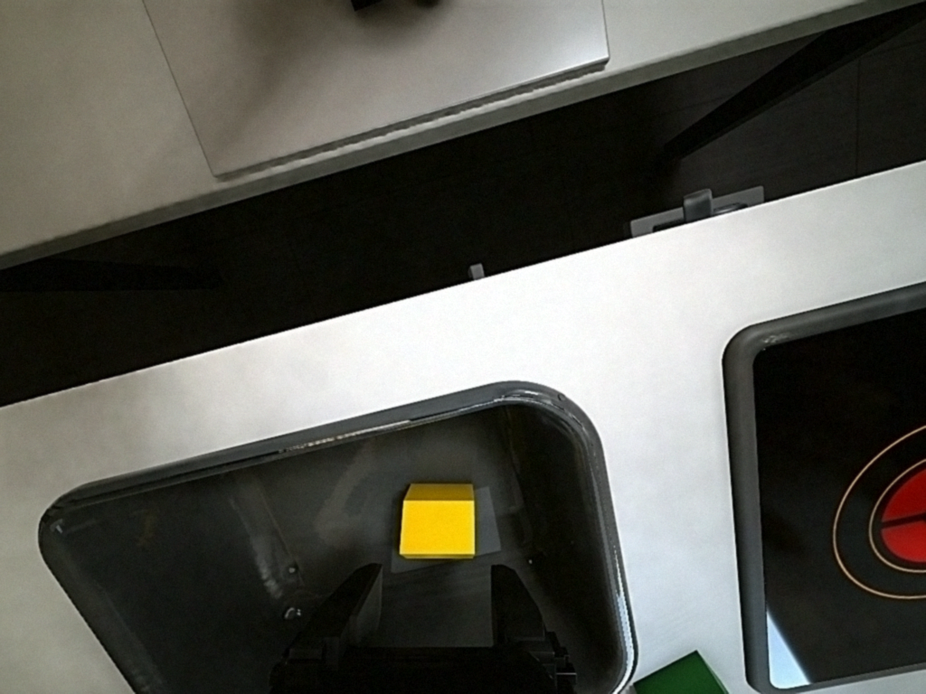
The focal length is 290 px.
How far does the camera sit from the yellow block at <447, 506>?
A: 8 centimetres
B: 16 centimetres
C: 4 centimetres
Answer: B
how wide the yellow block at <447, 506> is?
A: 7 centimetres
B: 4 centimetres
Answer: B
